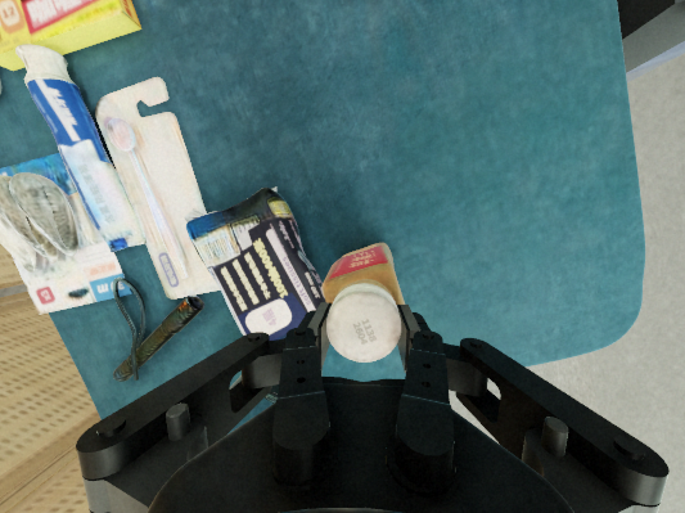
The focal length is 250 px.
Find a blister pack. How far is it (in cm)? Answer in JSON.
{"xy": [34, 208], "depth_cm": 25.5}
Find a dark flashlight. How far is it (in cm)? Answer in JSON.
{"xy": [158, 337], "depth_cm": 28.9}
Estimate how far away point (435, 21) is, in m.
0.25
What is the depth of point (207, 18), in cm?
25.7
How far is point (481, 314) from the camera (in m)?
0.30
